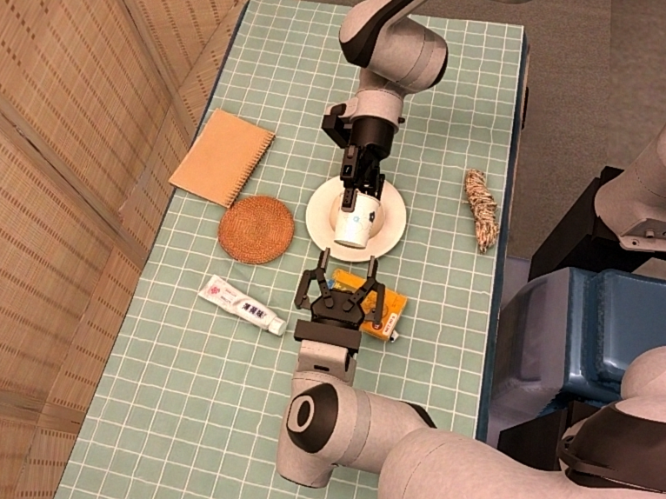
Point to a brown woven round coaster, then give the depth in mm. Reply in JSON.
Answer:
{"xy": [263, 231], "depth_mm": 1111}

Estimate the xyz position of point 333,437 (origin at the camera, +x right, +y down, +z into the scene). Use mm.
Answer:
(1, 221, 633)

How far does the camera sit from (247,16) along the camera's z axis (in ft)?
4.446

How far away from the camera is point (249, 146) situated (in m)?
1.192

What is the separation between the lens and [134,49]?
4.720 feet

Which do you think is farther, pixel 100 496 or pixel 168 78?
pixel 168 78

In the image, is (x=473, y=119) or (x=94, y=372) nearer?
(x=473, y=119)

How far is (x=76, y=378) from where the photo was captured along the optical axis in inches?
56.38

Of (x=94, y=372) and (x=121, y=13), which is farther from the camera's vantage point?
(x=94, y=372)

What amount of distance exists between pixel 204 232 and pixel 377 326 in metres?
0.410

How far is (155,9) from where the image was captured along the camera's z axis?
1.424 m

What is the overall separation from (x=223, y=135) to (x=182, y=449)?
65.9 cm

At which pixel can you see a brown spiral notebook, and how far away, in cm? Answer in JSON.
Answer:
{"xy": [219, 174], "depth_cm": 116.6}

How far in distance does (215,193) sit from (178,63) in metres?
0.658

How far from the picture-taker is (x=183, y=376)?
100.2cm

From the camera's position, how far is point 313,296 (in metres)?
1.058

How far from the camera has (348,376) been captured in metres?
0.752

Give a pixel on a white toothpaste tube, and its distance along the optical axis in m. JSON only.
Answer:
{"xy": [227, 296], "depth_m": 1.050}

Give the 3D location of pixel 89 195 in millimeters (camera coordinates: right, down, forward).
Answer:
(-597, -133, 1325)

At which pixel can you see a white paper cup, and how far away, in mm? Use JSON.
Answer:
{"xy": [349, 224], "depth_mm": 881}

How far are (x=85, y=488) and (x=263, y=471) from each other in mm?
308
